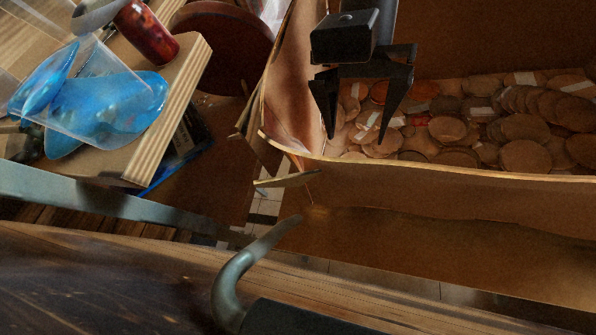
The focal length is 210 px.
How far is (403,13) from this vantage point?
0.956ft

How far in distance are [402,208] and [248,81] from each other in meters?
0.30

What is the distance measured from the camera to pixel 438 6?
0.28 meters

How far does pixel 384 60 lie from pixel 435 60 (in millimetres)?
205

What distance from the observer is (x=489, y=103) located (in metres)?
0.31

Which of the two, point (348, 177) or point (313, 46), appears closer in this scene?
point (313, 46)

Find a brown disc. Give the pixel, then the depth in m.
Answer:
(354, 110), 0.364 m

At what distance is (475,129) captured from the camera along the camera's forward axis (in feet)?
0.95

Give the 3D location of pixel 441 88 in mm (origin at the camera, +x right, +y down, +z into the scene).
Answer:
(239, -131, 347)

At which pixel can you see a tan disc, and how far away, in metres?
[441, 122], 0.309 metres

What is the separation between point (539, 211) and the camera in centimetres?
20.8

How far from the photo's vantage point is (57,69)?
0.14m

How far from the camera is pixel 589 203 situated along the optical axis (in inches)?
7.05

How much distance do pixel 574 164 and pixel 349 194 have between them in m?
0.26

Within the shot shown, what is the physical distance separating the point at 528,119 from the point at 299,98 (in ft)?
0.99

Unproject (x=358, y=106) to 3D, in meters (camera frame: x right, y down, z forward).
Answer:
(0.105, -0.106, 0.363)

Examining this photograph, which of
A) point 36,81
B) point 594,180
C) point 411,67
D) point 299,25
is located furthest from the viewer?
point 299,25

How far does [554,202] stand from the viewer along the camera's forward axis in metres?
0.19

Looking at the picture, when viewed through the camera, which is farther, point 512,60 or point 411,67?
point 512,60

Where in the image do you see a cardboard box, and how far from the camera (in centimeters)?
(284, 90), 23.1 centimeters
